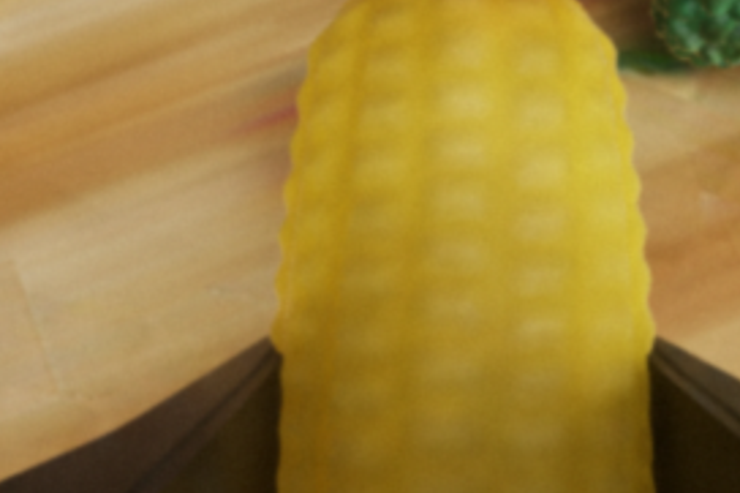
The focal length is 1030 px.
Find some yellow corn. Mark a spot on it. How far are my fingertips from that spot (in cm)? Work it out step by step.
Where the fingertips would meet: at (454, 362), depth ≈ 10.6 cm
Yellow corn: at (442, 221), depth ≈ 8.5 cm
Ahead = object depth − fingertip depth = 8.5 − 10.6 = -2.1 cm
Right of the fingertips ≈ -0.1 cm
Down from the fingertips ≈ -1.5 cm
Straight-line distance = √(ahead² + right² + down²) = √((-2.1)² + (-0.1)² + (-1.5)²) = 2.6 cm
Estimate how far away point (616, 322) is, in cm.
8.7
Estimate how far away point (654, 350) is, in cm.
9.3
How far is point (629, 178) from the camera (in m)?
0.09
